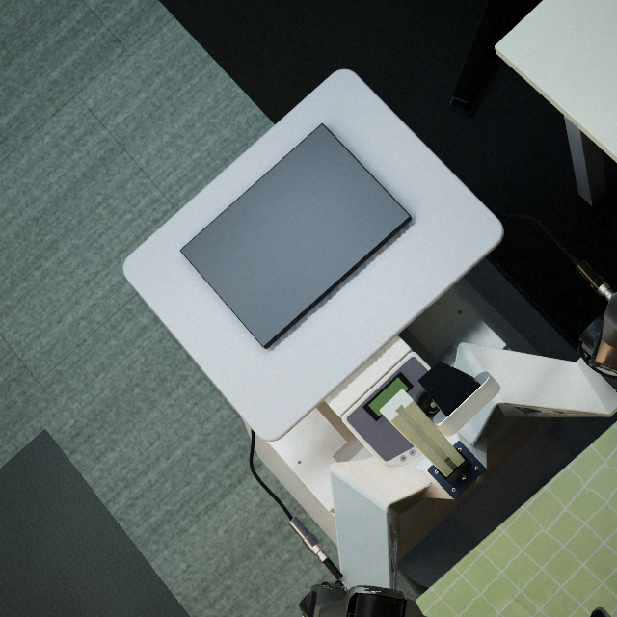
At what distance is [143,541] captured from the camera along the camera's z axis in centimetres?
320.5

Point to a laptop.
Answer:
[333, 197]

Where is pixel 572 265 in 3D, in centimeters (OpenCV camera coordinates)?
(56.3, -9.2, 313.1)

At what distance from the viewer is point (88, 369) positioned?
10.953 ft

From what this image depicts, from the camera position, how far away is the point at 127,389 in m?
3.30

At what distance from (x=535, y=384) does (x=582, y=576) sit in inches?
12.44

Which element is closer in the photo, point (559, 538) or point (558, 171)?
point (559, 538)

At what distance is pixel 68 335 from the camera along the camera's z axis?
337.2 centimetres

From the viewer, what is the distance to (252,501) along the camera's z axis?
10.399ft

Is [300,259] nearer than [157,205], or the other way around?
[300,259]

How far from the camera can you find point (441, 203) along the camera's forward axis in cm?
237.8

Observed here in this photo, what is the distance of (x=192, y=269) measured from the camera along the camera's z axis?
245.2 cm

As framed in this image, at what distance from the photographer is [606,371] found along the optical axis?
215.6cm

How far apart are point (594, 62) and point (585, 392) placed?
56.2 cm

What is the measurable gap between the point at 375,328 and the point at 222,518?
97.2 cm

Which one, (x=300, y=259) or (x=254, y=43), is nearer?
(x=300, y=259)

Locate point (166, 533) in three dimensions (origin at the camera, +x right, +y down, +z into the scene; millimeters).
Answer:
(-310, 491, 3197)

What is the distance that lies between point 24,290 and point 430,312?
1.29 m
